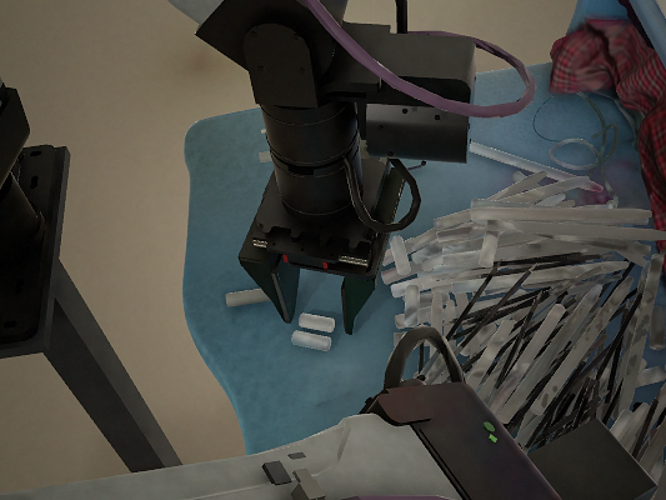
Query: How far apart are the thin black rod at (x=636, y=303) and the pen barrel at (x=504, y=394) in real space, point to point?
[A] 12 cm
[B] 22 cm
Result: [A]
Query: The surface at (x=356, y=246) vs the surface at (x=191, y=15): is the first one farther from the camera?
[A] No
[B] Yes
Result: [B]
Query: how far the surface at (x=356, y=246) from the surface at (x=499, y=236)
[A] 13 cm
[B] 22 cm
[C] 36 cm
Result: [A]
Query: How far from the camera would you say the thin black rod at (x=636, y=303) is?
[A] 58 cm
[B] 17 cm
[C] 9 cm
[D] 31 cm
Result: [A]
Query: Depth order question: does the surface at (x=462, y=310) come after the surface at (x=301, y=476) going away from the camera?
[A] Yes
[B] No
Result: [A]
